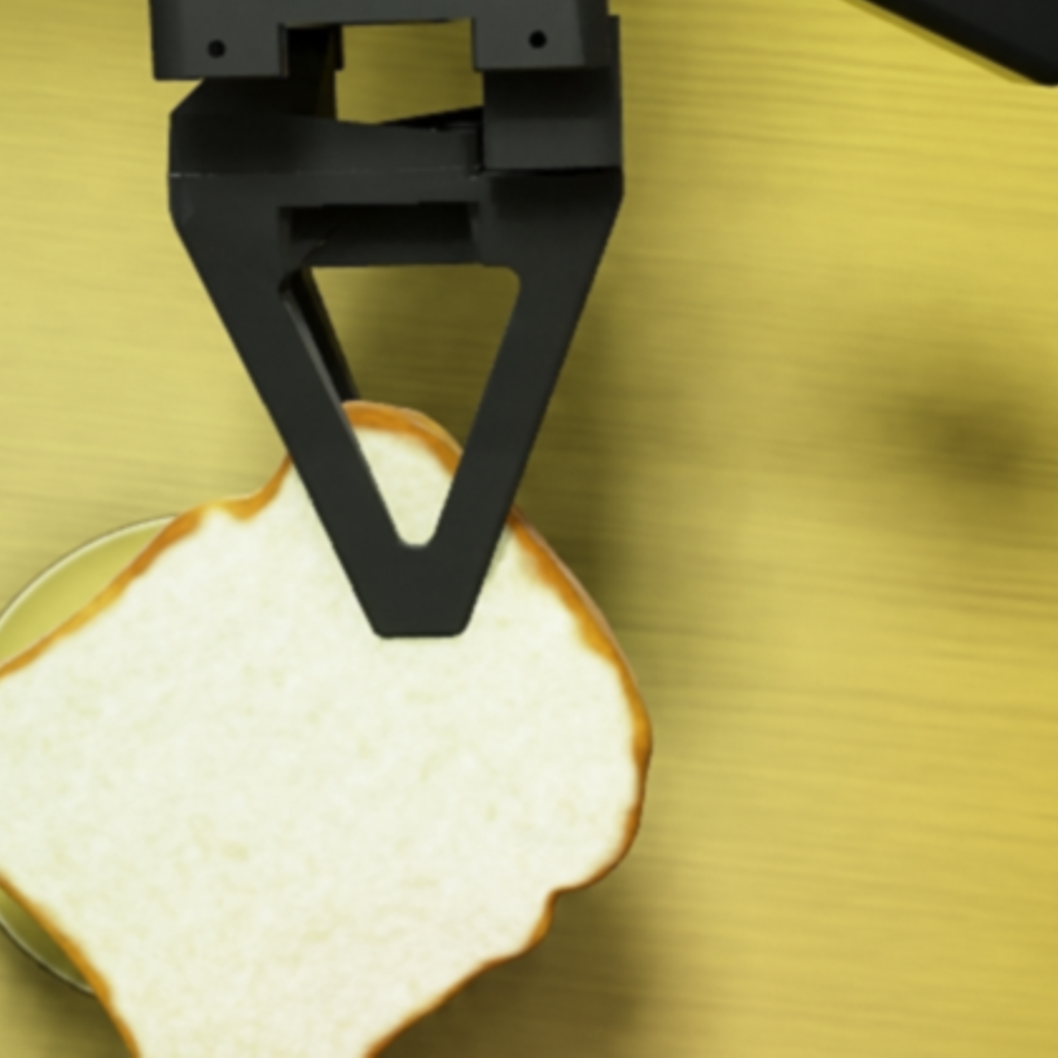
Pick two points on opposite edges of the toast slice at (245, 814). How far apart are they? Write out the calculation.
True span ≈ 10.2 cm
Edge pixels: (65, 952), (568, 569)
Apparent span = sqrt((568 - 65)^2 + (952 - 569)^2) = 632 px
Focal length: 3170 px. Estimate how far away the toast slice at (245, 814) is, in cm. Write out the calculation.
Distance from the camera = focal length * true span / apparent span = 3170 * 10.2 / 632 = 51.2 cm
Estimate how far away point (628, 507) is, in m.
0.623
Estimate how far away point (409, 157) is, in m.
0.466
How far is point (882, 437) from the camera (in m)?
0.630
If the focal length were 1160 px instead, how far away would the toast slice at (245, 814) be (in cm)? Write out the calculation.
Distance from the camera = focal length * true span / apparent span = 1160 * 10.2 / 632 = 18.7 cm
